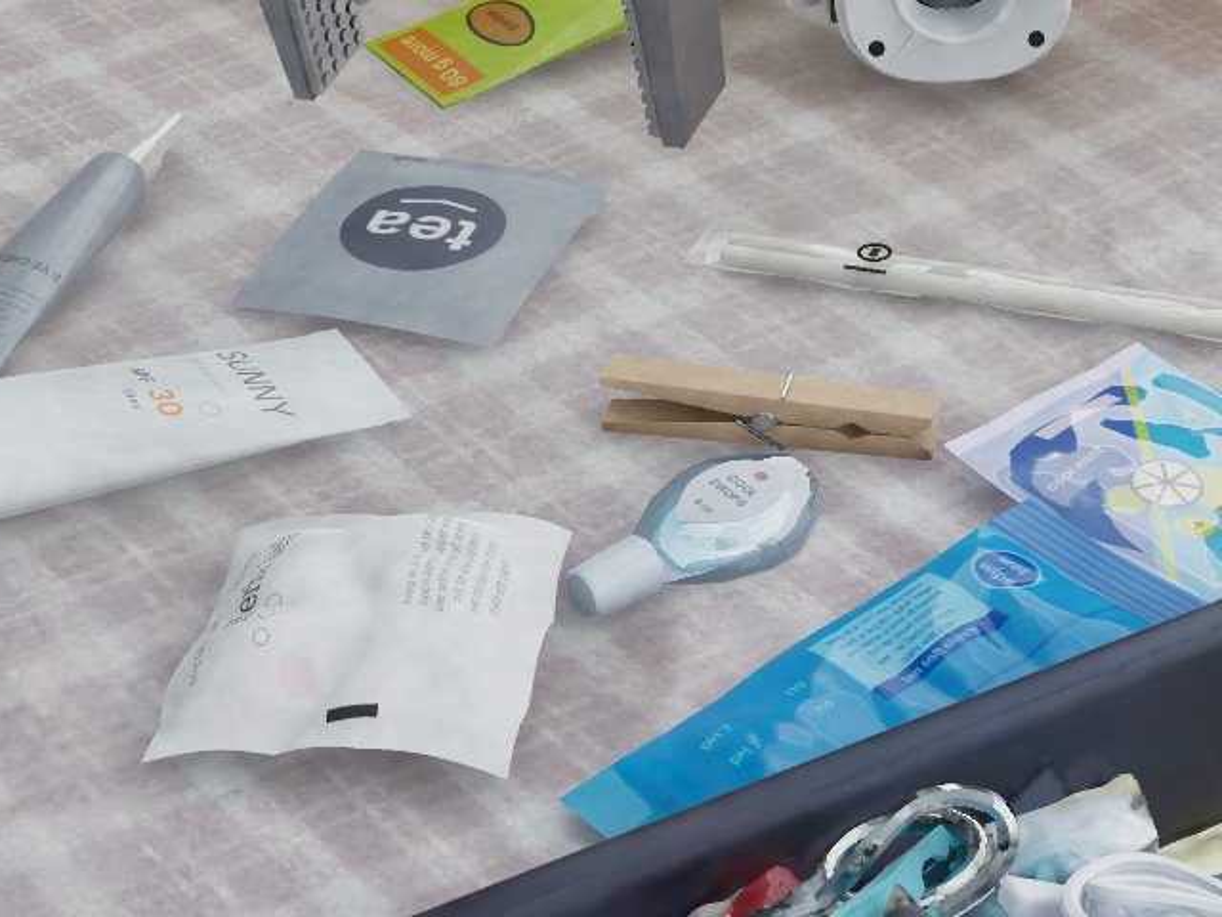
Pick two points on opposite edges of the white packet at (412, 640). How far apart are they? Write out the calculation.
Physical span ~ 6.6 cm
Endpoints: (204, 631), (539, 647)
Apparent span = sqrt((539 - 204)**2 + (647 - 631)**2) = 335 px
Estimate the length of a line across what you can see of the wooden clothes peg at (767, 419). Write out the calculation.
Physical span ~ 1.5 cm
Endpoints: (765, 444), (772, 374)
Apparent span = sqrt((772 - 765)**2 + (444 - 374)**2) = 70 px
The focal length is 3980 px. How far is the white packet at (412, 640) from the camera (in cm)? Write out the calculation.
Distance = focal length * physical span / apparent span = 3980 * 6.6 / 335 = 78.4 cm
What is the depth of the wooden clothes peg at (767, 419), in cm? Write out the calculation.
Distance = focal length * physical span / apparent span = 3980 * 1.5 / 70 = 85.3 cm
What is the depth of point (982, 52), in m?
0.974
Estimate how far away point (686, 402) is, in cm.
85.4
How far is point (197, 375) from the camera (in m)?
0.873
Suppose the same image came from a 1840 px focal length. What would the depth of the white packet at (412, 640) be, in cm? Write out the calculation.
Distance = focal length * physical span / apparent span = 1840 * 6.6 / 335 = 36.3 cm
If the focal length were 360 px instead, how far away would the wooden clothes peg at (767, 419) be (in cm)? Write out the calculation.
Distance = focal length * physical span / apparent span = 360 * 1.5 / 70 = 7.7 cm
